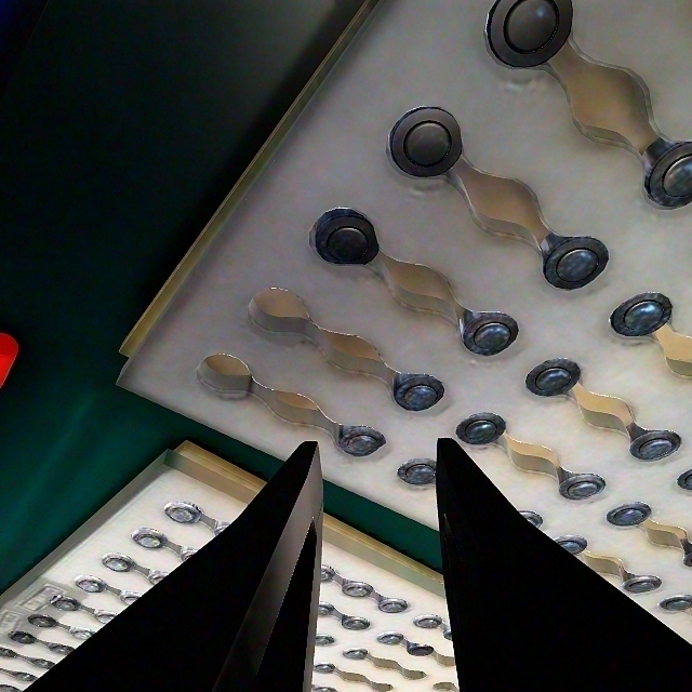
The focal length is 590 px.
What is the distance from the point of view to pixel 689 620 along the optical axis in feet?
0.696

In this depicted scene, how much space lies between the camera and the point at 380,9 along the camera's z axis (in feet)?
0.280

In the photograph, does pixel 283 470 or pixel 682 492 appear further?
pixel 682 492

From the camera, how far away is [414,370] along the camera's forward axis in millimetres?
132

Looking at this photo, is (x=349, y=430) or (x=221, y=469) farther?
(x=221, y=469)

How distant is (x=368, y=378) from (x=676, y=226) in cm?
6.8

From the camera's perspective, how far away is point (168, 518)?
199mm

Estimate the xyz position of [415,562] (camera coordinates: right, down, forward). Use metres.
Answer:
(0.027, 0.085, 0.231)

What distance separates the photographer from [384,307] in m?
0.121

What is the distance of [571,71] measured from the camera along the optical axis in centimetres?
9.6

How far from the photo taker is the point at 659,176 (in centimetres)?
10.1

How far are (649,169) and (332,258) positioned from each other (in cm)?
5.7

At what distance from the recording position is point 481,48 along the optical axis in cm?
8.8

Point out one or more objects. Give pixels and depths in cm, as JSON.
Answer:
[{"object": "short metallic cylinder", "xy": [412, 396], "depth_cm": 13.7}, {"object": "white rectangular slab", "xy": [28, 616], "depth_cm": 24.8}, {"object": "dark grey round disc", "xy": [489, 341], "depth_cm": 12.5}, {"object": "dark blue-grey disc", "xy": [582, 258], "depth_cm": 11.2}]

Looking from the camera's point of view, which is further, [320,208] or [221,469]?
[221,469]

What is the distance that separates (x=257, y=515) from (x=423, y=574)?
17.0 centimetres

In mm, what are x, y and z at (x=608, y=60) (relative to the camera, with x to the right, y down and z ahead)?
(39, -43, 89)

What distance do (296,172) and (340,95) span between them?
0.015 meters
